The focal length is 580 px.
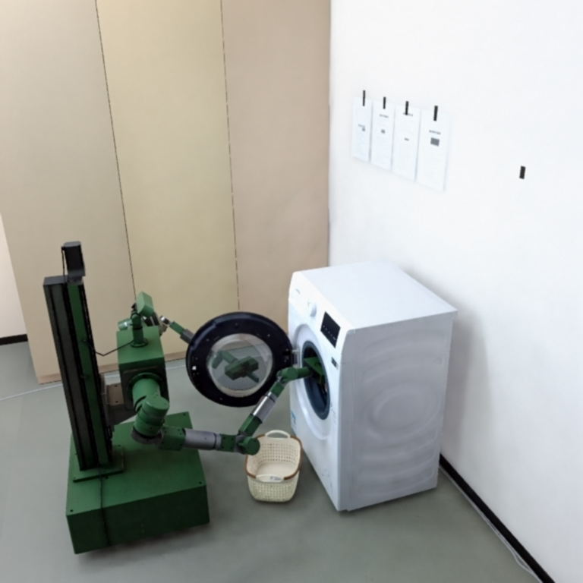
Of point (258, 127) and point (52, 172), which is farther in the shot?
point (258, 127)

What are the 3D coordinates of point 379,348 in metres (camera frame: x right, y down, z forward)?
(0.320, 0.209, 2.133)

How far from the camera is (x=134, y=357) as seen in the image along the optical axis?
83.23 inches

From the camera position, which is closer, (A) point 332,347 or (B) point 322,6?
(A) point 332,347

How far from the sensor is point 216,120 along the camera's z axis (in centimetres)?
312.8

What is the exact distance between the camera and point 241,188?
3311 millimetres

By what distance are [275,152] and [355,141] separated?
19.48 inches

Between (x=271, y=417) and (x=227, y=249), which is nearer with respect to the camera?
(x=271, y=417)

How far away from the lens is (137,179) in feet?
10.182

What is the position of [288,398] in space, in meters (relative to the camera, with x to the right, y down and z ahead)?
(-0.019, 0.584, 3.182)

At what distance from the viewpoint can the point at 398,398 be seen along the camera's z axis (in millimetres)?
2251

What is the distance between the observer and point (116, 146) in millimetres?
3009

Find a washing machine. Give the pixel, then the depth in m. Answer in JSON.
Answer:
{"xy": [363, 421], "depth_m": 2.240}

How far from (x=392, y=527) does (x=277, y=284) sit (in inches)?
66.64

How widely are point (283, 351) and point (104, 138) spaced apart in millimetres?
1439

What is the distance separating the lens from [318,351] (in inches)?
93.20

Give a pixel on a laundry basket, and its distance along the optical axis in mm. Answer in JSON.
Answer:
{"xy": [275, 484], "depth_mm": 2406}

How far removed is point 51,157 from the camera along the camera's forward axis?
9.601 ft

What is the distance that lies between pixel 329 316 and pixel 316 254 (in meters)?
1.464
